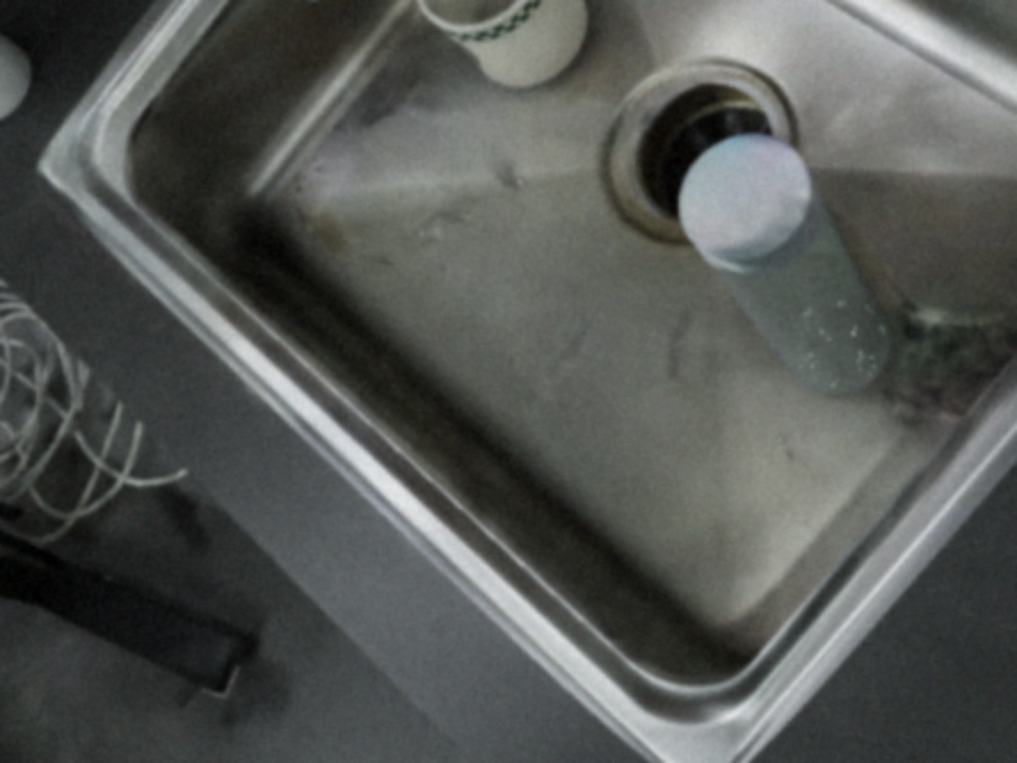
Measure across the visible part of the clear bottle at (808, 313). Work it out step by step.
True size ≈ 5.5 cm
Edge pixels: (765, 340), (865, 280)
Size in pixels = √((865 − 765)² + (340 − 280)²) = 117 px
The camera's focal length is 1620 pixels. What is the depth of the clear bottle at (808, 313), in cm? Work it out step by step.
Distance from the camera = focal length × true size ÷ size in pixels = 1620 × 5.5 ÷ 117 = 76.2 cm
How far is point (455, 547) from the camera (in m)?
0.794
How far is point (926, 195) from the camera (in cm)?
87.3
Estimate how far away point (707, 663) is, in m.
0.849
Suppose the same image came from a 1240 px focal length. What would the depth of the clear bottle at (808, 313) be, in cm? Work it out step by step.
Distance from the camera = focal length × true size ÷ size in pixels = 1240 × 5.5 ÷ 117 = 58.3 cm
